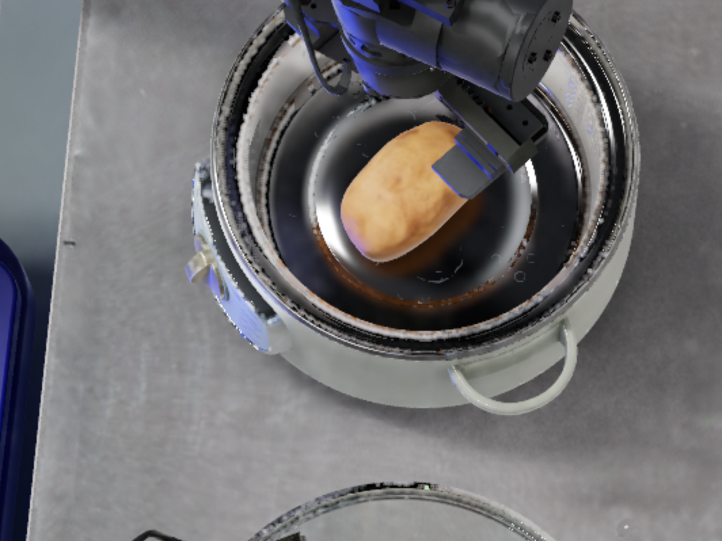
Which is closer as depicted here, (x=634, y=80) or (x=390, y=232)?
(x=390, y=232)

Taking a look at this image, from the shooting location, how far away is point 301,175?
1.52 meters

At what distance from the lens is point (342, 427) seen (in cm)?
152.7

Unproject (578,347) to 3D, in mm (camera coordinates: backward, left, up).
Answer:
(-1537, -131, -46)

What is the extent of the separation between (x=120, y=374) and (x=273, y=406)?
3.70 inches

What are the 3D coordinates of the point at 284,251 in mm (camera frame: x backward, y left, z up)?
(-1506, 45, 11)

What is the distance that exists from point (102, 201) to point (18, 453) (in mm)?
701

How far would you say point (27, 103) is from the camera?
2.38 meters

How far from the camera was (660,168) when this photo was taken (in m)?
1.57

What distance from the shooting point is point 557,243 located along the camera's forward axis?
150.6 cm

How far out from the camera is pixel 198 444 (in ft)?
5.00

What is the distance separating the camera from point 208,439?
1526 millimetres

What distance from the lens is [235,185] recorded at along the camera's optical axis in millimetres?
1434

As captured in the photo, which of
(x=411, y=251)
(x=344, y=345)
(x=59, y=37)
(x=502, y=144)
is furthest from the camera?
(x=59, y=37)

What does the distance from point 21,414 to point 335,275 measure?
78.1 cm

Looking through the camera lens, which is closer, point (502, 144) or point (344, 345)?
point (502, 144)

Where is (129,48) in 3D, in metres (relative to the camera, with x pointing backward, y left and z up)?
(-1.591, 0.143, 0.138)

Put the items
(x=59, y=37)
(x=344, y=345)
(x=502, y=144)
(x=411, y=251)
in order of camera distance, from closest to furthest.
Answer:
(x=502, y=144) < (x=344, y=345) < (x=411, y=251) < (x=59, y=37)

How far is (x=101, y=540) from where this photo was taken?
1511 mm

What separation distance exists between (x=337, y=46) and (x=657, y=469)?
338mm

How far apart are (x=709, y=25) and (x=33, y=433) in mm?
920

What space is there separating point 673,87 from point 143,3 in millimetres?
332
